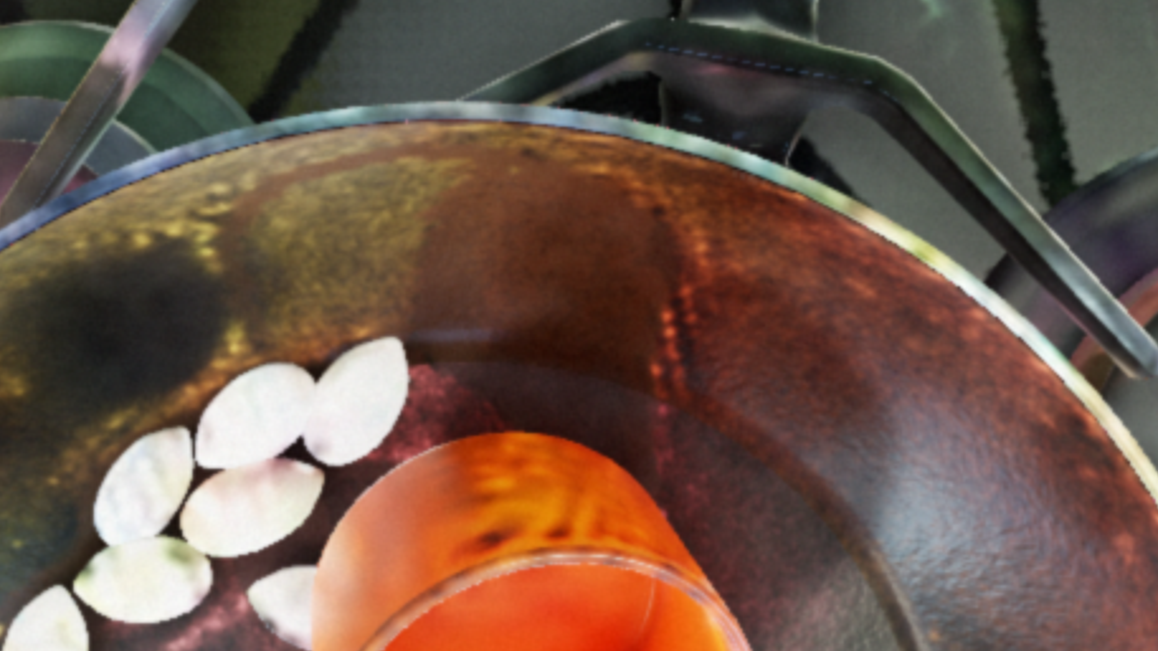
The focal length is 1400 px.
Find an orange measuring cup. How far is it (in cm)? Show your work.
Location: (500, 553)
Opposite edges: (311, 639), (746, 639)
Span in the image = 746 − 311 = 435 px
Real span ≈ 5.1 cm
Depth = focal length × real span ÷ span in the image = 1400 × 5.1 ÷ 435 = 16.4 cm
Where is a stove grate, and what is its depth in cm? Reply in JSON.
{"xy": [715, 87], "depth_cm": 21.2}
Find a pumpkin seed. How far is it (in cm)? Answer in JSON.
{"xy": [59, 639], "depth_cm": 20.0}
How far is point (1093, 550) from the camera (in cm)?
17.9
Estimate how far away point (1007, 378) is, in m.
0.171
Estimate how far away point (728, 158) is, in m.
0.159
